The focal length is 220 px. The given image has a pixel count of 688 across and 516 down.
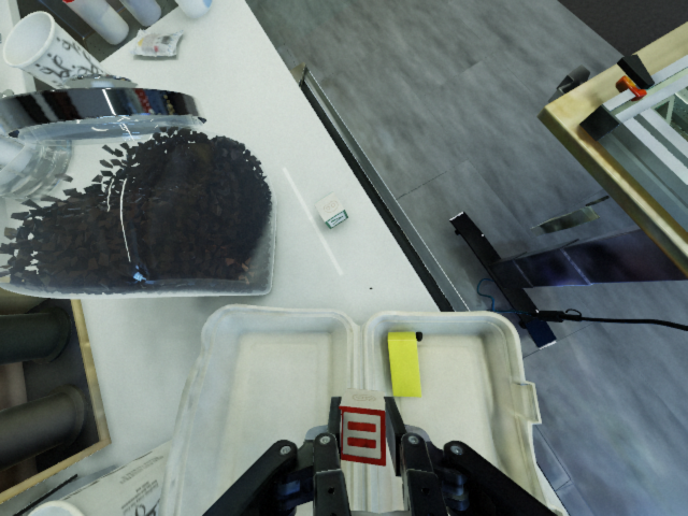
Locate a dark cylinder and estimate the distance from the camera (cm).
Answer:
(60, 417), 28.7 cm

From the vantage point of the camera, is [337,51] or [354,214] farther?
[337,51]

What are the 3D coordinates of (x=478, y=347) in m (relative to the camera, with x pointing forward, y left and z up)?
(0.233, -0.143, -0.095)

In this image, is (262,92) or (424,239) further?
(424,239)

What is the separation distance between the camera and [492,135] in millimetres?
1148

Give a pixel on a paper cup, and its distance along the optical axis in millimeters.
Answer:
[36, 38], 326 millimeters

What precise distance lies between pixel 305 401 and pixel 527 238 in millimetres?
1233

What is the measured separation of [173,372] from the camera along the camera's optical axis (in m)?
0.31

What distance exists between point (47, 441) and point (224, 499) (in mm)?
406

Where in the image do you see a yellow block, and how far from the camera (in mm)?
(407, 366), 230 mm

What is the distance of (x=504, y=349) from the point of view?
207 mm

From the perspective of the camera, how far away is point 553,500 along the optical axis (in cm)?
21.2

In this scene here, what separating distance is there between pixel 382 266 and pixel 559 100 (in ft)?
1.46

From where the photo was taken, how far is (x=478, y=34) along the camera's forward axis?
49.45 inches

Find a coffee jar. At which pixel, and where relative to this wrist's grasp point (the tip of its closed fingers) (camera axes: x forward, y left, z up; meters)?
[138, 205], offset (-0.020, 0.137, 0.138)

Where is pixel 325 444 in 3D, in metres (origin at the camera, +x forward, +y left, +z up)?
(0.106, 0.009, -0.090)

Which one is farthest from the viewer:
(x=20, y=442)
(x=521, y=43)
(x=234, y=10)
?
(x=521, y=43)

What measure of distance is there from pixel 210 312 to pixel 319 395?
19.0 cm

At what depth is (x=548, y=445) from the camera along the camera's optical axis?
0.90 metres

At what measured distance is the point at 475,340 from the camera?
0.773 feet

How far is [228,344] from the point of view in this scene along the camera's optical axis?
9.54 inches
